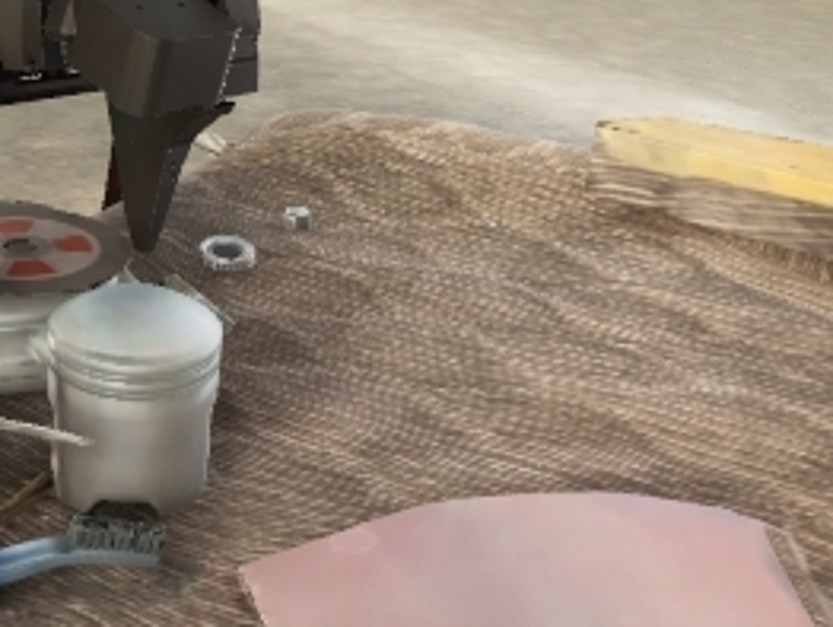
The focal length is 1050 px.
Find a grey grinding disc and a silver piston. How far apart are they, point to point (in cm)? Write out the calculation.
Grey grinding disc: at (65, 246), depth: about 48.5 cm
Silver piston: at (154, 370), depth: about 36.1 cm
Offset in the image plane: about 8.2 cm
Depth offset = 48.5 - 36.1 = 12.4 cm
Straight-line distance = sqrt(offset in the image plane^2 + depth offset^2) = sqrt(8.2^2 + 12.4^2) = 14.9 cm
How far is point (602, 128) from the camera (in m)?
0.65
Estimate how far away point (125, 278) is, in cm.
52.1
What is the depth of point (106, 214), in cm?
65.5
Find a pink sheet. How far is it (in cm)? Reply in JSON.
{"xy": [360, 612], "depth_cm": 32.9}
